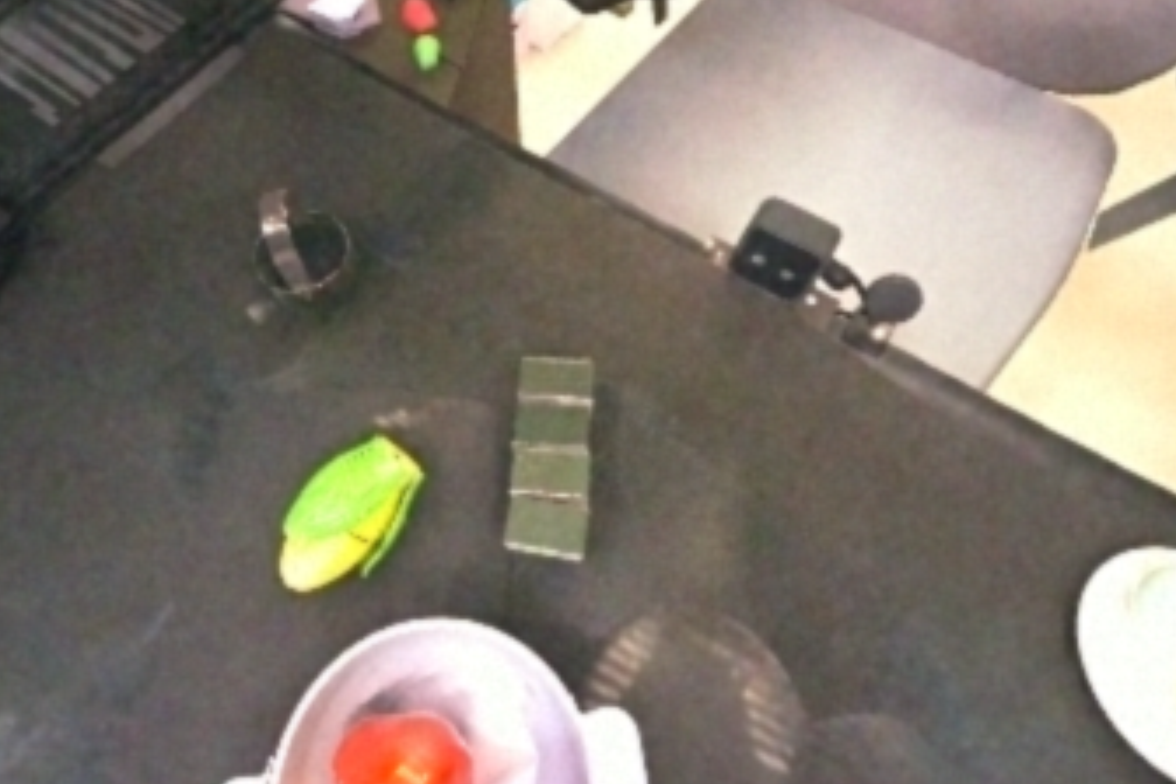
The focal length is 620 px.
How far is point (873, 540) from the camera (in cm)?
30.7
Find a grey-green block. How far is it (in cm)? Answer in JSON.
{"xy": [526, 477], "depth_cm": 28.6}
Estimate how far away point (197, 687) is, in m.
0.287
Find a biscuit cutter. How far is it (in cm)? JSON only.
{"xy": [281, 232], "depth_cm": 31.0}
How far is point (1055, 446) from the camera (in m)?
0.325
